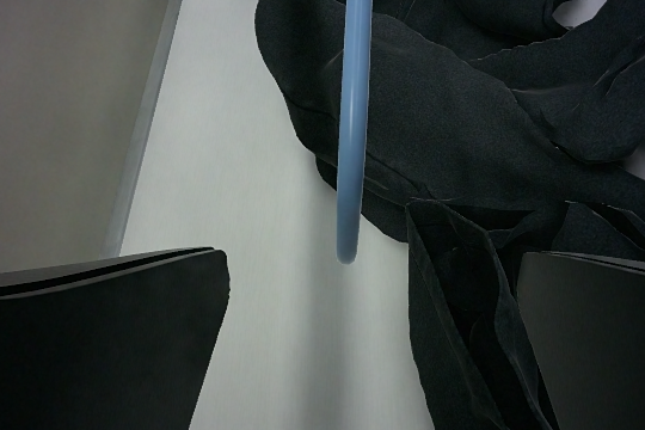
Question: if the hand moves 20 centimetres straight ahead, does it still fall short of the spot at pixel [643, 237]
Reply YES or NO.
Answer: NO

Question: How far do I shift left or right to line up with the spot at pixel [620, 29]?
Answer: Close to 16.9 centimetres to the right.

Question: Would a 22 centimetres advance of the TCP along its approach vector fall short of the spot at pixel [332, 344]? Reply YES or NO.
Answer: NO

